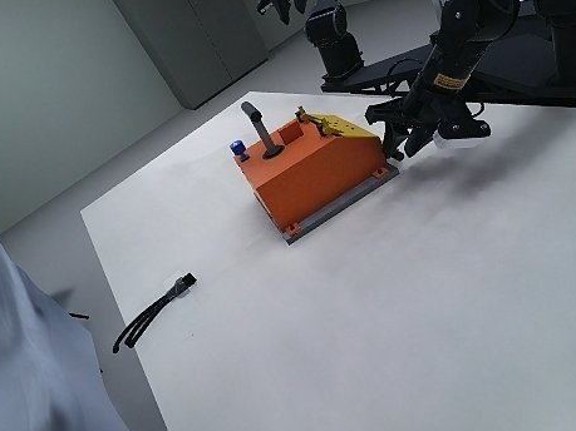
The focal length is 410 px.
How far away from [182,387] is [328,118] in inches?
19.77

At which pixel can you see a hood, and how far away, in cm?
(285, 179), 62.8 cm

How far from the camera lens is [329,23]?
0.98 metres

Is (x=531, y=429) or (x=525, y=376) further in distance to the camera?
(x=525, y=376)

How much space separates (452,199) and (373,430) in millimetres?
323

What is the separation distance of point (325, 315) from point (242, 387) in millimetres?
130

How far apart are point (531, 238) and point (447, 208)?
0.12 meters

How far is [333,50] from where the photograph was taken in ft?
3.35

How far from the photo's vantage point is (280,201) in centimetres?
64.1

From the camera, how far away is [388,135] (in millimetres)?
622

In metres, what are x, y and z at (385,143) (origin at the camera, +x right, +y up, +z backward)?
(0.151, 0.112, -0.630)

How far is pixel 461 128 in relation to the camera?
1.677ft

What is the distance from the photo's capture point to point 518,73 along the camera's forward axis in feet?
2.27

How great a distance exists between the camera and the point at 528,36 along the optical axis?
773 millimetres

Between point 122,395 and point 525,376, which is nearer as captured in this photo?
point 525,376

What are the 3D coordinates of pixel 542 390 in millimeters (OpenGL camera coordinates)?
(212, -145, -350)

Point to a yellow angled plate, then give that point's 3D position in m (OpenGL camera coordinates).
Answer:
(345, 128), at (0.096, 0.147, -0.682)

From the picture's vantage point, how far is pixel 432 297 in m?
0.47

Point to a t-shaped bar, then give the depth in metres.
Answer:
(260, 127), 0.657 metres

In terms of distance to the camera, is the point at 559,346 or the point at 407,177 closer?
the point at 559,346
